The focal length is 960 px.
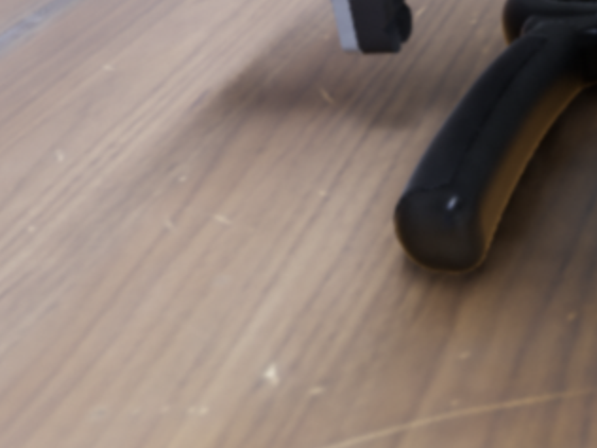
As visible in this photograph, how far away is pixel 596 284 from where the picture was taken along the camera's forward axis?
0.203m

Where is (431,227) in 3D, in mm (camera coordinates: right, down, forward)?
(29, 1, 206)

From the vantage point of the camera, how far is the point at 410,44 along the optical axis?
1.071 ft

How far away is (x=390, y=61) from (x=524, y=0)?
5.3cm

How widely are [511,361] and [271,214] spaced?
0.089 meters

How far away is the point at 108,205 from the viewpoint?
0.931ft

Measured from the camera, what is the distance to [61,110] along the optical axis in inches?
13.78

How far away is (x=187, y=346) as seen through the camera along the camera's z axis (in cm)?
22.0

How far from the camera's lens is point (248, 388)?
0.204 meters

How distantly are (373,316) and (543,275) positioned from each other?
0.127 feet

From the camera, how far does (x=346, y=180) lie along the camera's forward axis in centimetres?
26.3

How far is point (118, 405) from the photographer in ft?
0.689

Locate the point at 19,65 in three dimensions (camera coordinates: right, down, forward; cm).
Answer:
(-11.3, -6.5, 39.9)

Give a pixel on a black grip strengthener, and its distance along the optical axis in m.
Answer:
(535, 78), 0.243 m
